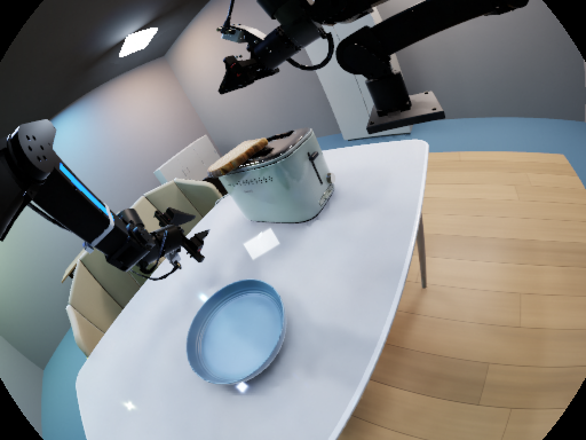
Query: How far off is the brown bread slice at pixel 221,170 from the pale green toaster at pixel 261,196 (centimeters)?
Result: 11.5
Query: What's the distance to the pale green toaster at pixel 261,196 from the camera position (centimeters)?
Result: 54.3
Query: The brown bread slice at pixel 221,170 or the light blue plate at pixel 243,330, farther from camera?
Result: brown bread slice
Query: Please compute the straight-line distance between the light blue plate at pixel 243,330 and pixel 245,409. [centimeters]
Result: 14.5
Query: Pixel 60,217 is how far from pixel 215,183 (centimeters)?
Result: 204.1
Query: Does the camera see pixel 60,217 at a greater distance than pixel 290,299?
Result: no
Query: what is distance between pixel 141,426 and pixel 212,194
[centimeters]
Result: 95.9
